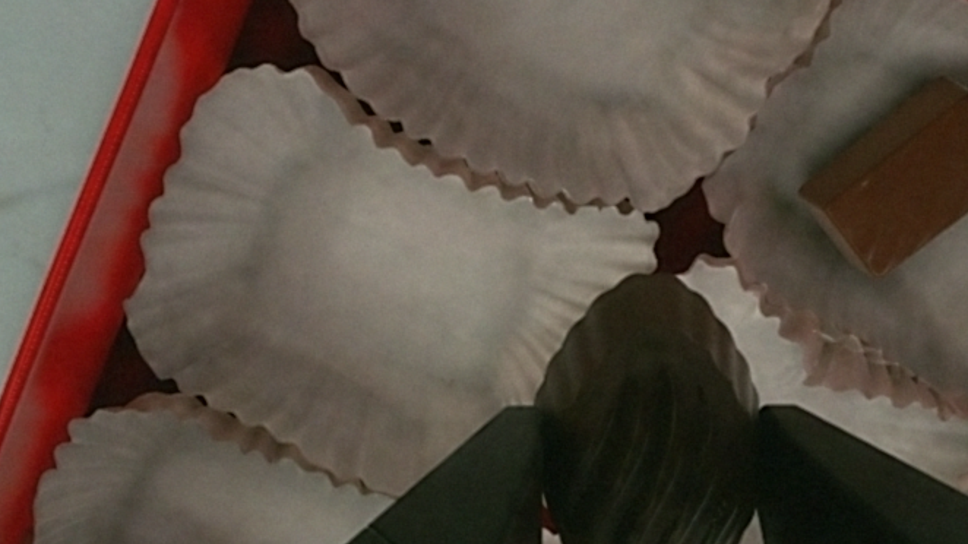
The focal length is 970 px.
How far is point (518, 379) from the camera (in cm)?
19.4
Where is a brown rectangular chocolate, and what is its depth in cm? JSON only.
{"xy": [933, 152], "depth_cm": 17.6}
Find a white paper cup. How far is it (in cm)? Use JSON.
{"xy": [635, 25], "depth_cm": 18.1}
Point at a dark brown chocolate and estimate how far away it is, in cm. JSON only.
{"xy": [660, 445], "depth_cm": 9.6}
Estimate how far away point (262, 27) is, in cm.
17.4
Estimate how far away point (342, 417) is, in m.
0.19
